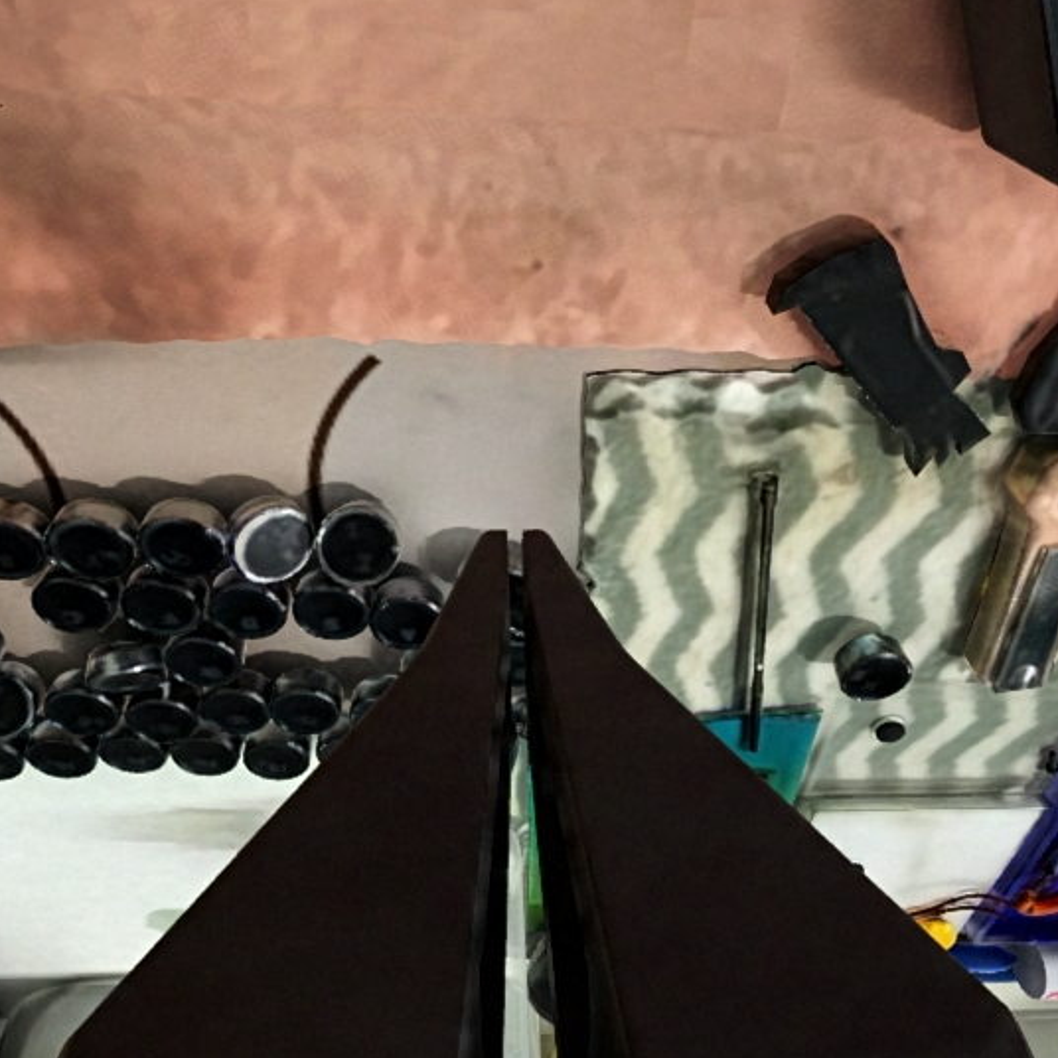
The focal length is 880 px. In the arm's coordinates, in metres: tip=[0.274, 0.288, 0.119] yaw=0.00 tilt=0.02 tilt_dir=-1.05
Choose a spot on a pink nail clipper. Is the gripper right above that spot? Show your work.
Pink nail clipper: pixel (1051, 506)
Where the gripper would land: (503, 350)
Offset right in the image ≈ 0.108 m
Offset up in the image ≈ -0.033 m
Image right, in the arm's axes = (cos(yaw), sin(yaw)) = (cos(0.00), sin(0.00)) = (1.000, 0.000)
Image up, in the arm's axes = (-sin(yaw), cos(yaw)) = (0.000, 1.000)
Move = offset right · image right + offset up · image up = 0.108 · (1.000, 0.000) + (-0.033) · (0.000, 1.000) = (0.108, -0.033) m
Target = tip + move = (0.274, 0.288) + (0.108, -0.033) = (0.382, 0.255) m
Distance to move = √(0.108² + (-0.033)²) = 0.113 m
Lined up (within 0.02 m)? 0.113 ≥ 0.02, so no
